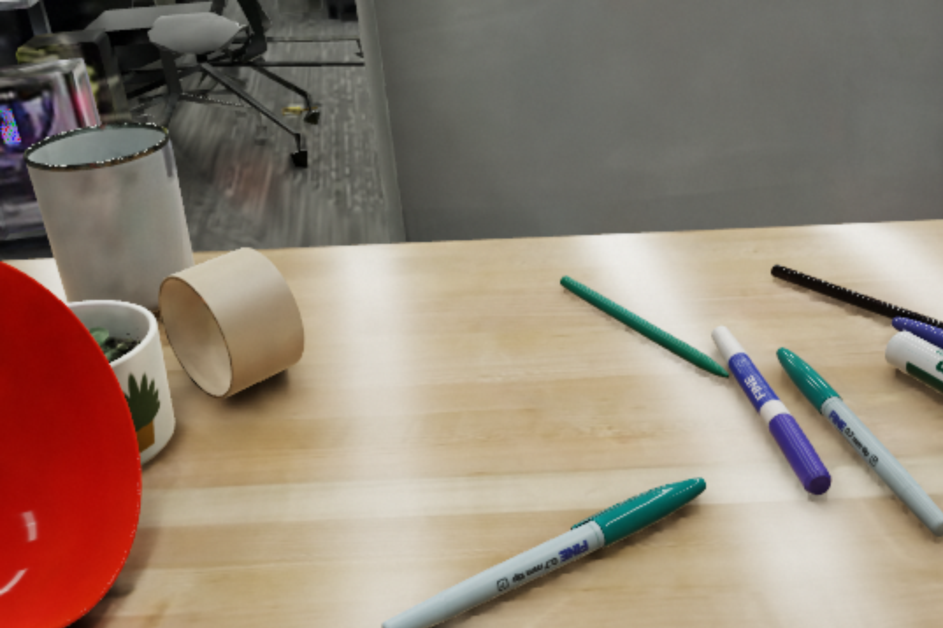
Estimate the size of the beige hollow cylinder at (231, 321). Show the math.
Actual size ≈ 6.2 cm
Edge pixels: (205, 262), (259, 381)
Size in pixels = sqrt((259 - 205)^2 + (381 - 262)^2) = 131 px
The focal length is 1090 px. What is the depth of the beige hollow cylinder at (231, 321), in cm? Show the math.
Distance = focal length * actual size / size in pixels = 1090 * 6.2 / 131 = 51.6 cm
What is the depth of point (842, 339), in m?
0.556
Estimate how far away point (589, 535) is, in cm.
41.1
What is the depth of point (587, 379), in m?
0.533
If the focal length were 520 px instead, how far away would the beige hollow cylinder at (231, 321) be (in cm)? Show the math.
Distance = focal length * actual size / size in pixels = 520 * 6.2 / 131 = 24.6 cm
